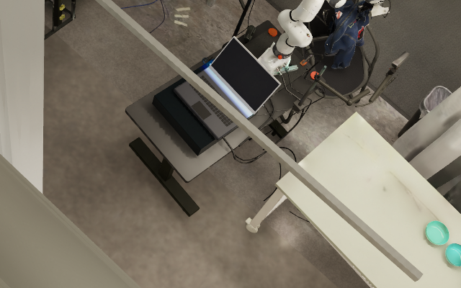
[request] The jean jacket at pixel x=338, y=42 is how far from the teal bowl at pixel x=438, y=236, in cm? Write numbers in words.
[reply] one hundred thirty-nine centimetres
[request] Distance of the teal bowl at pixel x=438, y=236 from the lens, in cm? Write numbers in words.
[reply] four hundred six centimetres
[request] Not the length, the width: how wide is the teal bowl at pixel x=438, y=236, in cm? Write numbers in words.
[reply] fifteen centimetres
